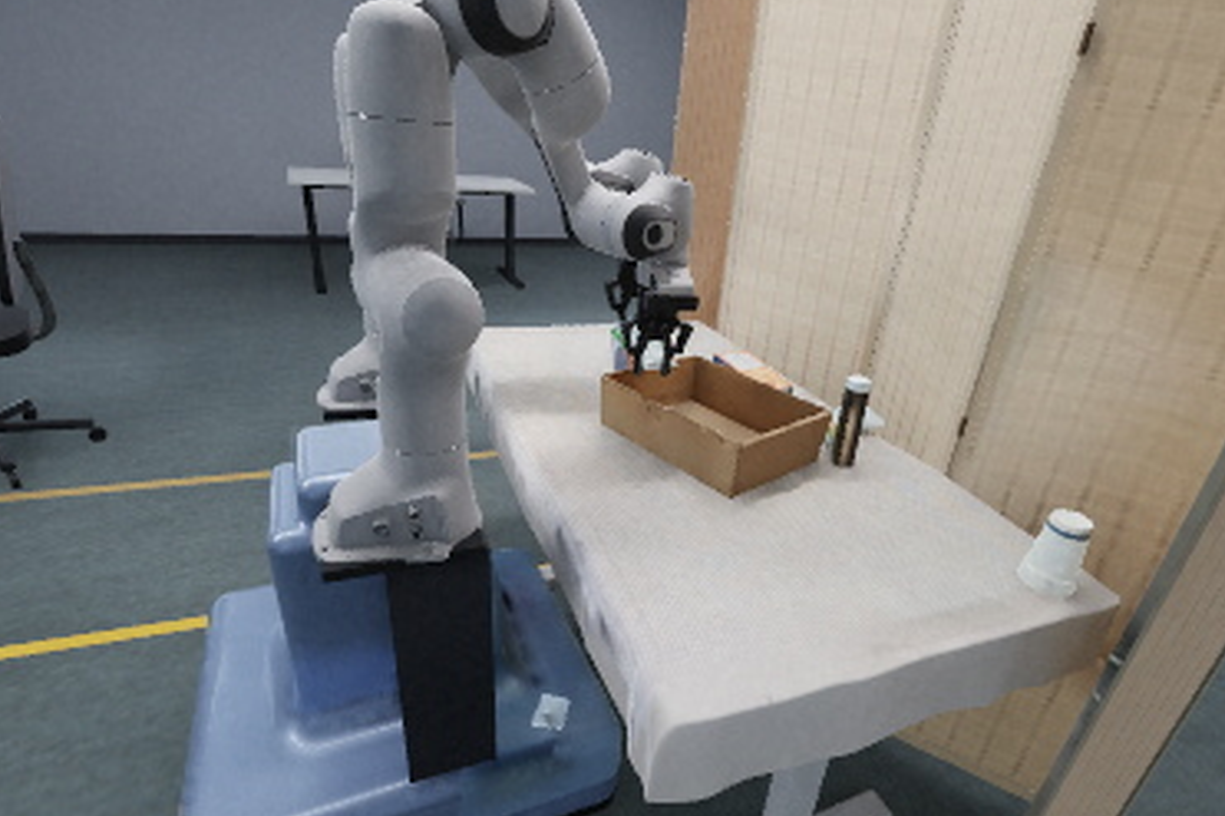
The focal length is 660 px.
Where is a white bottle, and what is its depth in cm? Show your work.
Position in the image: (1058, 553)
Edges: (1042, 590), (1066, 532)
Apparent span = √((1066 - 1042)² + (590 - 532)²) = 63 px
Physical span ≈ 9.3 cm
Distance = focal length · physical span / apparent span = 660 · 9.3 / 63 = 97.4 cm
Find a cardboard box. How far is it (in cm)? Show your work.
Position in the image: (675, 424)
Edges: (601, 379), (806, 465)
Apparent span = √((806 - 601)² + (465 - 379)²) = 222 px
Physical span ≈ 42.5 cm
Distance = focal length · physical span / apparent span = 660 · 42.5 / 222 = 126.4 cm
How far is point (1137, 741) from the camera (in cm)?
109.3
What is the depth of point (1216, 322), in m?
0.993
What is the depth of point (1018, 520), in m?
1.246
